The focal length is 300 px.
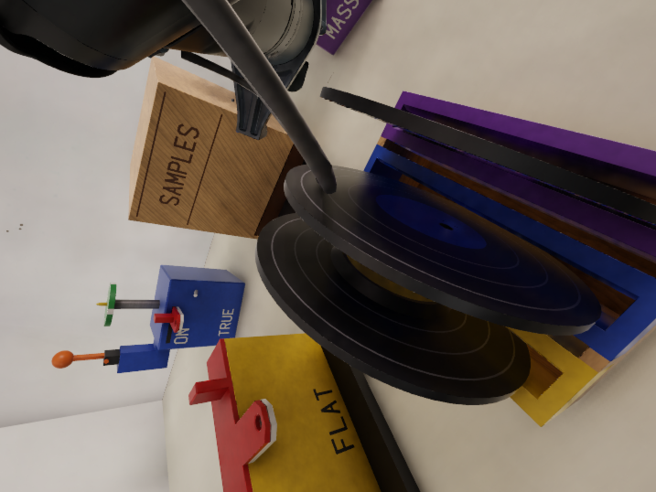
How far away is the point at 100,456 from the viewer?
69.5 cm

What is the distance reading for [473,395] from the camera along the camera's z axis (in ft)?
0.343

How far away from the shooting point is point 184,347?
0.465 m

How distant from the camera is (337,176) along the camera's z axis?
16.8 cm

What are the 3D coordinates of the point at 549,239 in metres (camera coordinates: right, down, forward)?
(0.094, -0.003, 0.127)

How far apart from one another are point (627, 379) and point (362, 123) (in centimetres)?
28.7

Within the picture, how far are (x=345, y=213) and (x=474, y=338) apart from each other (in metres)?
0.085

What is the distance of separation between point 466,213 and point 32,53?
20.6 cm

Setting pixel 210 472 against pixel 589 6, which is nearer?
pixel 589 6

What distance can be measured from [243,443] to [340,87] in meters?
0.375

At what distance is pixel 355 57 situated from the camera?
0.350 meters

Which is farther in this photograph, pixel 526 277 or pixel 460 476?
pixel 460 476

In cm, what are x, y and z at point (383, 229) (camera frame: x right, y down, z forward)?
(2.1, -0.6, 11.5)

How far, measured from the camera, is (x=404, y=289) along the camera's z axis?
5.73 inches

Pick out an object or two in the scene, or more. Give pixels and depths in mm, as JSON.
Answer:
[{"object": "blue box machine", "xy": [202, 318], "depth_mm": 474}, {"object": "record", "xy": [440, 132], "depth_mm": 76}]

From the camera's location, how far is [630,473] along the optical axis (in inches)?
5.68

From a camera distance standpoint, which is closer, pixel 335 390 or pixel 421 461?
pixel 421 461

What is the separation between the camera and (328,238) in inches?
3.89
